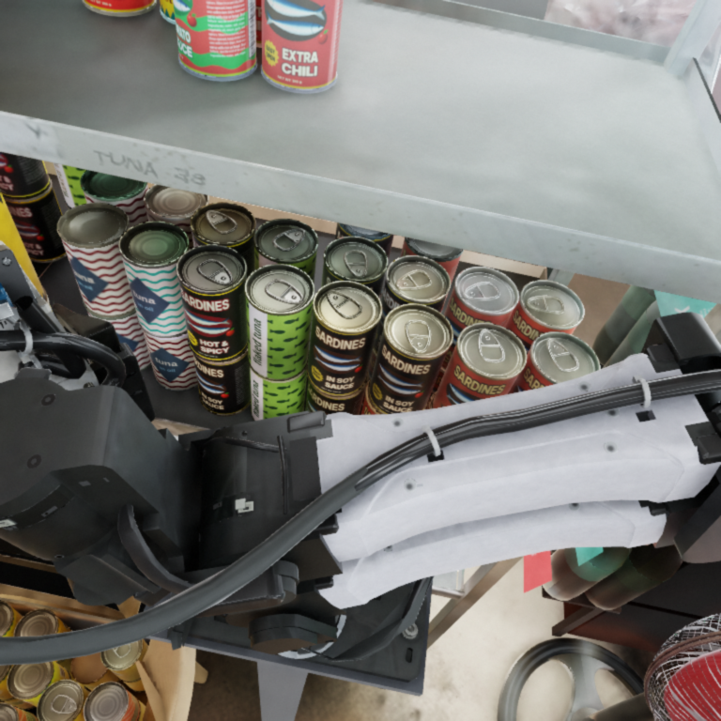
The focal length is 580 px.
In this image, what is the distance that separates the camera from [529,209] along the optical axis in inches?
13.74

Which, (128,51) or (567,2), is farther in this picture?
(567,2)

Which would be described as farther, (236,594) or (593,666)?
(593,666)

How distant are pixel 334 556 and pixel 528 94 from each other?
362mm

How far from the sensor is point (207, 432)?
30.6 centimetres

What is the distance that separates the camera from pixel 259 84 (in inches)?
15.66

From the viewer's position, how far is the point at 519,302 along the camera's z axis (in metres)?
0.48

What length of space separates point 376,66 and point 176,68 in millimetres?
144

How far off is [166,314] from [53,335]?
21.9cm

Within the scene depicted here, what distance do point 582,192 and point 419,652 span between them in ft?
1.16

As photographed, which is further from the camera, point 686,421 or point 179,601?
point 686,421

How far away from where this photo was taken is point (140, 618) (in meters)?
0.20

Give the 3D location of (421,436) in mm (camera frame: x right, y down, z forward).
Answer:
(28, 35, 268)

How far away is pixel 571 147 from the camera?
39.9 centimetres

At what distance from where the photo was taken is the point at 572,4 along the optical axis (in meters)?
0.60

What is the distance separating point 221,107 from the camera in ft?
1.23

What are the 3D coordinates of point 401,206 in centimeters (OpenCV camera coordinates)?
(2.2, -8.3, 31.0)
